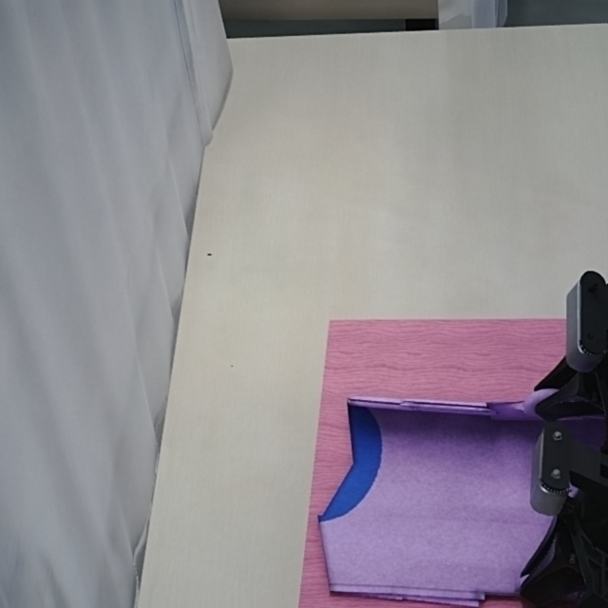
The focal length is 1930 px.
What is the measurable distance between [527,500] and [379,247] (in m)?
0.517

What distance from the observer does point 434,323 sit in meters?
1.858

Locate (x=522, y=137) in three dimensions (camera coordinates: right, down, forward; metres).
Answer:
(0.255, -0.194, 2.248)

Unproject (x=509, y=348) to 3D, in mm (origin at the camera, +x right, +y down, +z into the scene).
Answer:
(194, 42, 1822)

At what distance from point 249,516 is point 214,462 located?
0.083 metres

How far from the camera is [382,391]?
70.49 inches

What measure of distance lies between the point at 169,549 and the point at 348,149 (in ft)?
2.096

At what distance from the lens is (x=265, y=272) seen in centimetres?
209.7

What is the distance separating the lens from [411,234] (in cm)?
212.8

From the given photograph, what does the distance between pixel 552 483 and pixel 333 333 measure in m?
0.436

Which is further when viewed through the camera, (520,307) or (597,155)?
(597,155)

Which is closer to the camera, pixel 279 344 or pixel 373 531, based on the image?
pixel 373 531

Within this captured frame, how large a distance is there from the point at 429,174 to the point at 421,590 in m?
0.727

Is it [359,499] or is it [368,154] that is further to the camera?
[368,154]

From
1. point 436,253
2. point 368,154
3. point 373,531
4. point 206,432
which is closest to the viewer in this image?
point 373,531

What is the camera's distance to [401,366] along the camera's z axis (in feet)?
5.955

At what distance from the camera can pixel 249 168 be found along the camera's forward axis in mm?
2244

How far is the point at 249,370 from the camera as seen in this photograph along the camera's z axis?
1.979 metres

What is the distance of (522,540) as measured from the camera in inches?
64.06

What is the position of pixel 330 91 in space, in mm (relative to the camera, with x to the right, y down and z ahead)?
(32, -258, 2351)

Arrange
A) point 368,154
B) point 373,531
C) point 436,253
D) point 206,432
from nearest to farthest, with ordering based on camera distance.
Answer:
point 373,531
point 206,432
point 436,253
point 368,154

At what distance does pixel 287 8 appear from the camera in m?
2.536

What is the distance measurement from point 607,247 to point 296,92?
0.474 metres
